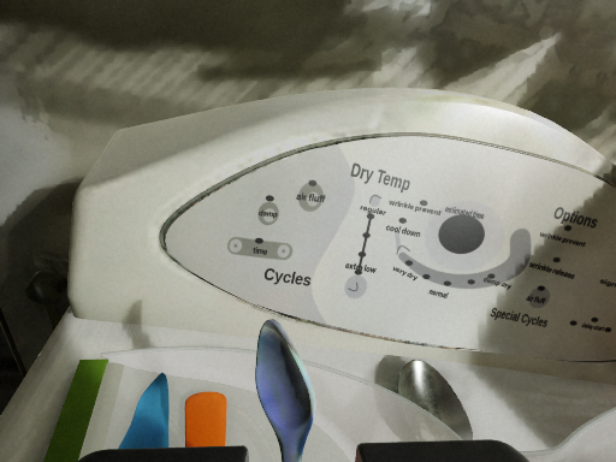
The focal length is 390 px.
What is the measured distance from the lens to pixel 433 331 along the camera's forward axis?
255 mm

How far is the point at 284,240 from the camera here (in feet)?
0.76

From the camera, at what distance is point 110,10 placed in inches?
17.07

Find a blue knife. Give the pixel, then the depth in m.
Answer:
(154, 413), 0.209 m

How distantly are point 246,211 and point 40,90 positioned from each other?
1.395 feet

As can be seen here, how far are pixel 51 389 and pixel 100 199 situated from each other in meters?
0.11

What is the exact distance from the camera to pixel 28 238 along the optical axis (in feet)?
2.06

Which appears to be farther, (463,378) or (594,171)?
(463,378)

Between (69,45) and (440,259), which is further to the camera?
(69,45)

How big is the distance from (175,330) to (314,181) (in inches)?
5.22

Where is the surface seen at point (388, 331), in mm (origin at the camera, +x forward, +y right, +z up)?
(251, 52, -65)

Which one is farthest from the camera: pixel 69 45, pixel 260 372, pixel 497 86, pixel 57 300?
pixel 57 300

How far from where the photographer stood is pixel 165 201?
0.735 ft

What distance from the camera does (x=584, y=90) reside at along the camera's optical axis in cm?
52.6

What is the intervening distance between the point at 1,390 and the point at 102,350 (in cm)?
104.2

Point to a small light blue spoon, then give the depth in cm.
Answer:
[283,402], 13.8 cm

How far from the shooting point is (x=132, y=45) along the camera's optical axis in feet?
1.50

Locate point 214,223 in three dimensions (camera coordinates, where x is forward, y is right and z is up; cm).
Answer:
(22.6, -5.4, 0.5)

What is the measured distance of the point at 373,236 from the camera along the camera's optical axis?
0.24m
